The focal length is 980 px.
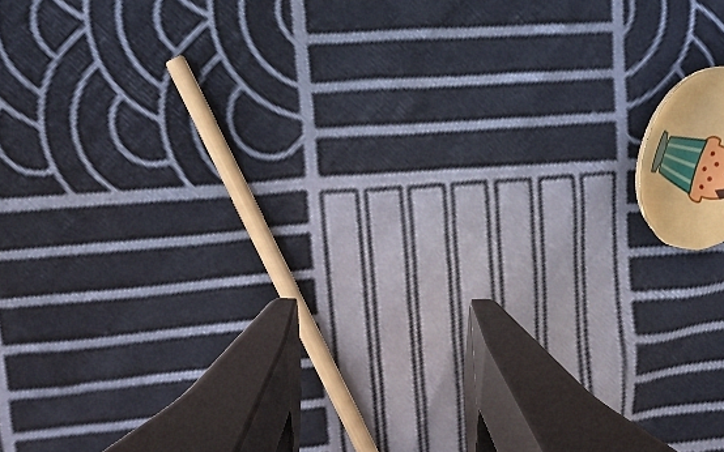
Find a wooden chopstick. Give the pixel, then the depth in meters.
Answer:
(324, 357), 0.231 meters

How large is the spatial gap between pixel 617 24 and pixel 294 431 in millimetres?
157

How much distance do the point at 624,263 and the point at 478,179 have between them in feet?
0.143

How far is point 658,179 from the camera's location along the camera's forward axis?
0.235 metres

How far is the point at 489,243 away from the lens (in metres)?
0.239

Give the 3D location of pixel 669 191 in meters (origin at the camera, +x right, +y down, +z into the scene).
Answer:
(0.075, -0.008, 0.238)

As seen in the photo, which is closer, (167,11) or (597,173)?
(167,11)

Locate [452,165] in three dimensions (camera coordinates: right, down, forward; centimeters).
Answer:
(2.2, -1.4, 23.5)

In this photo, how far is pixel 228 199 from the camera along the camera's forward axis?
226 millimetres

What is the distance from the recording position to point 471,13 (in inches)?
9.06

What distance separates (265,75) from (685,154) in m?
0.103

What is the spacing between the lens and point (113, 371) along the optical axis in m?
0.227

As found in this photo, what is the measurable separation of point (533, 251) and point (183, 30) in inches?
3.83

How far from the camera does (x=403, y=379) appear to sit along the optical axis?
24.0 centimetres

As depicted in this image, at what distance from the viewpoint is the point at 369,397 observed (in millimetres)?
239

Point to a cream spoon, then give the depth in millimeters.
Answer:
(720, 171), 243 millimeters

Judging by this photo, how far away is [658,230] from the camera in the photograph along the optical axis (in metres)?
0.228
